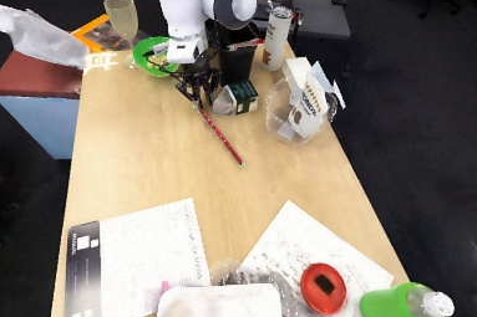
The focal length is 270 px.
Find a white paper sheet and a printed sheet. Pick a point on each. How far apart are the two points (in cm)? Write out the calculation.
White paper sheet: at (297, 239), depth ≈ 63.1 cm
Printed sheet: at (143, 252), depth ≈ 59.0 cm
Difference across the image ≈ 34.1 cm
Depth difference = 63.1 − 59.0 = 4.1 cm
Total distance = √(difference across the image² + depth difference²) = √(34.1² + 4.1²) = 34.3 cm
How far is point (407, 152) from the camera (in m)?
1.726
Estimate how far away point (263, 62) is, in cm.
94.2
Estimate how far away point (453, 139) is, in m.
1.812
